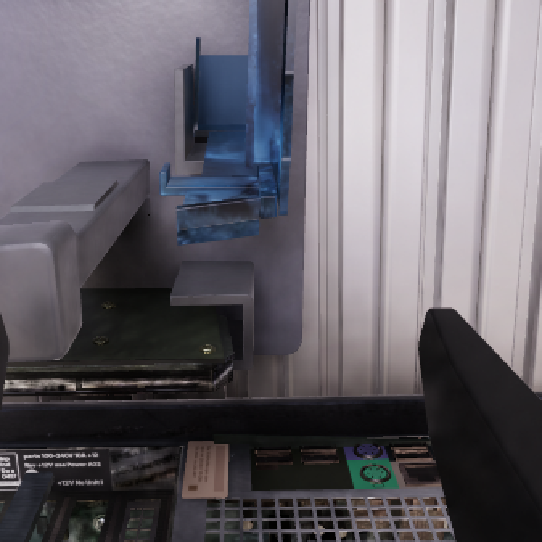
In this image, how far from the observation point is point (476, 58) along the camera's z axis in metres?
0.275

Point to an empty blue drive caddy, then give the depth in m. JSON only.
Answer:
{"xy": [253, 123], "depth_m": 0.145}

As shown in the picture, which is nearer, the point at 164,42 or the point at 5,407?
the point at 164,42

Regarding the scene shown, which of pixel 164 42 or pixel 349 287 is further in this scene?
pixel 349 287

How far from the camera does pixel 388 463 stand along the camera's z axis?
28.3cm

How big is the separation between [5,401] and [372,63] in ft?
0.664

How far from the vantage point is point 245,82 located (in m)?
0.266

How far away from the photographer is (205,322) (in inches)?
10.08

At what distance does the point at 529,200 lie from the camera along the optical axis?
30.4 centimetres

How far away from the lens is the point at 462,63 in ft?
0.903

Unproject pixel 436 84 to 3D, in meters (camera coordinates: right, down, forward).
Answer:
(0.064, -0.072, 0.289)

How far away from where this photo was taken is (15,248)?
0.144 m

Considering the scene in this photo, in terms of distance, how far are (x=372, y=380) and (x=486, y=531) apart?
21.1cm

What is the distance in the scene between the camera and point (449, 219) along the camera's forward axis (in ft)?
0.960

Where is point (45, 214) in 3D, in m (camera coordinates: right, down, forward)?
(-0.060, -0.015, 0.194)

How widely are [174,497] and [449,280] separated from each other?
137 mm

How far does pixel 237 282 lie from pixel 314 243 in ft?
0.145
